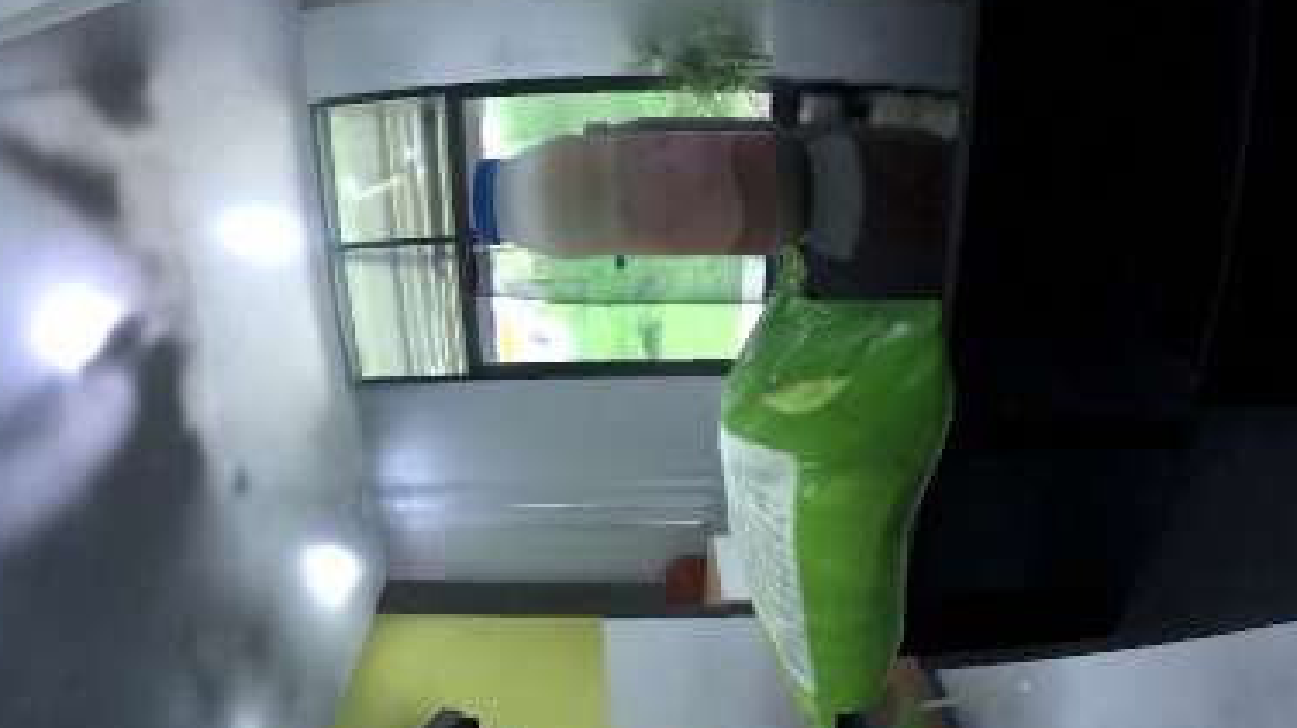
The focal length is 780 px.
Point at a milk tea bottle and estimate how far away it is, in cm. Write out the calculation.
Pixel: (691, 201)
Edges: (493, 200), (813, 189)
Apparent size = sqrt((813 - 493)**2 + (200 - 189)**2) = 320 px
Real size ~ 15.2 cm
Distance = focal length * real size / apparent size = 780 * 15.2 / 320 = 37.0 cm
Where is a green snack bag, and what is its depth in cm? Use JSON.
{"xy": [802, 505], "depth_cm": 18.8}
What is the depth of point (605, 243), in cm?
36.5
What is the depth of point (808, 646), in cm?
20.4
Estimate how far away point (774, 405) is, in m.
0.19
